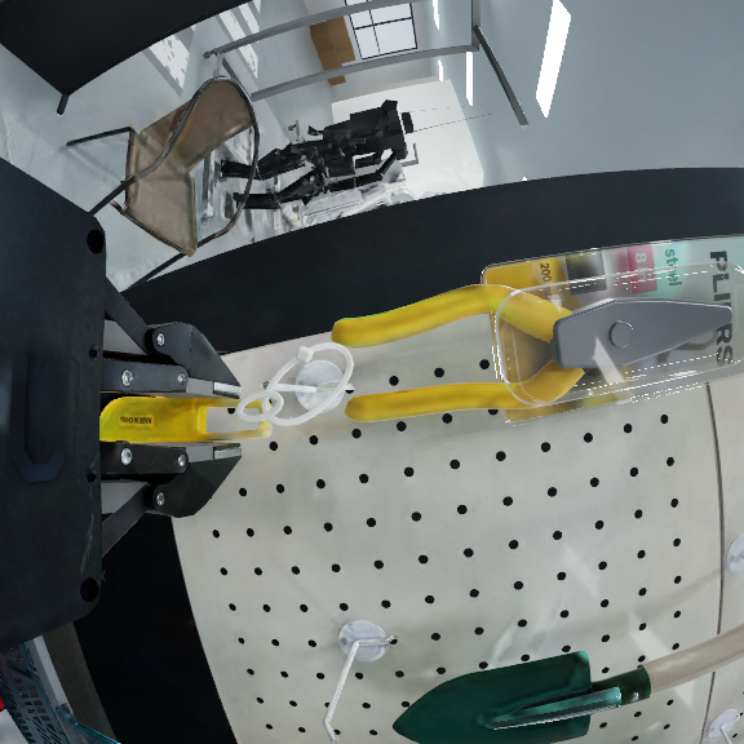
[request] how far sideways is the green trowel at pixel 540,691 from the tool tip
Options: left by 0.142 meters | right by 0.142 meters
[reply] right by 0.142 meters
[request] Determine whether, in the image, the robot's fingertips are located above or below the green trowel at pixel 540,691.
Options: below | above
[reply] above
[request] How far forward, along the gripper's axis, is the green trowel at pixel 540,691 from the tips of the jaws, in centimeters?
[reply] 2.6 centimeters
